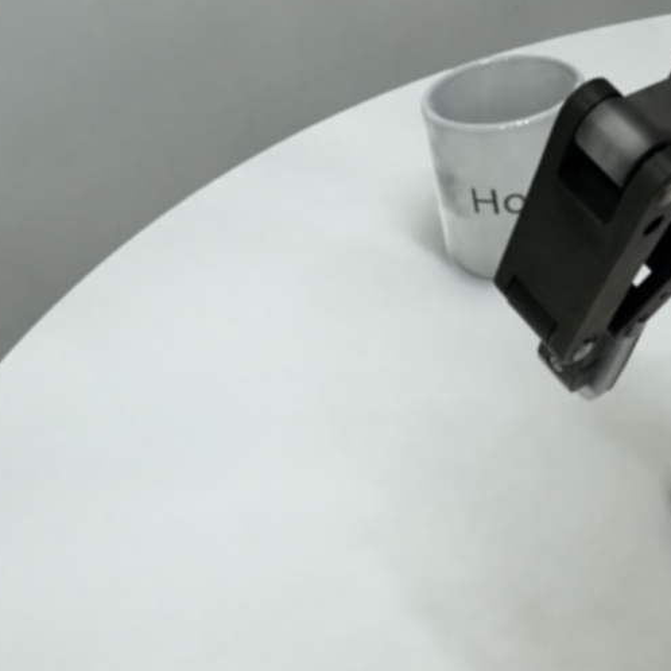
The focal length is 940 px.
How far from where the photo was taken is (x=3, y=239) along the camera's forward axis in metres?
0.88

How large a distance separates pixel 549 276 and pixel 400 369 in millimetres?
285

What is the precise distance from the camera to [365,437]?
0.44 metres

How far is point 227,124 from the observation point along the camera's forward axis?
37.09 inches

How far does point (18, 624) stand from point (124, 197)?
58.5cm

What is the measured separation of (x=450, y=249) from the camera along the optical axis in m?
0.52

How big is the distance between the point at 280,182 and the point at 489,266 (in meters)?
0.20

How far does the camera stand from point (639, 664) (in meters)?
0.32

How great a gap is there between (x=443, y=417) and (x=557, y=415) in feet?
0.17

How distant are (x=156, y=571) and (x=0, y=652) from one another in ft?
0.23

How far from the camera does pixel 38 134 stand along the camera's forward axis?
0.86 metres

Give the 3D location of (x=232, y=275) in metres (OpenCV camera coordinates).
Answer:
(-0.061, -0.036, 0.574)

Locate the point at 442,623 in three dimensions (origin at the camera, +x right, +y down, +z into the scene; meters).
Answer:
(0.041, 0.109, 0.353)

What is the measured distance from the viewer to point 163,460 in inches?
18.11

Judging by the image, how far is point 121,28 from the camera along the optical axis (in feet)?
2.79

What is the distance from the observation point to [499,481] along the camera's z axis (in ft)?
1.31

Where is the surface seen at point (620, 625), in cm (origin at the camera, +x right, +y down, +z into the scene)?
(10.4, 10.6, 33.4)

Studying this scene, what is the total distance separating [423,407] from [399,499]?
0.06 metres
